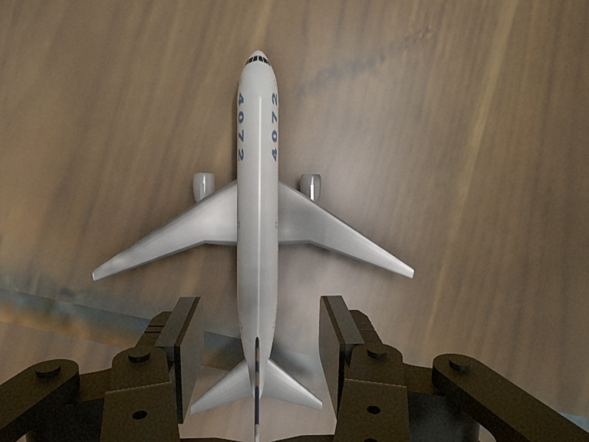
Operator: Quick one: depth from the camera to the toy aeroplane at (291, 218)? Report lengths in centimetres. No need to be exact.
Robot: Approx. 19cm.
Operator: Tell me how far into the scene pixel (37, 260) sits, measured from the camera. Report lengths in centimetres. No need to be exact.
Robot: Approx. 20cm.
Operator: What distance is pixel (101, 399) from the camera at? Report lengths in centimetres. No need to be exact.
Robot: Approx. 10cm.
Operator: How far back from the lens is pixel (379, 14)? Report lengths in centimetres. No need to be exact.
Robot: Approx. 20cm.
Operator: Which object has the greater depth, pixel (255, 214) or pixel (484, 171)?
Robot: Pixel (484, 171).
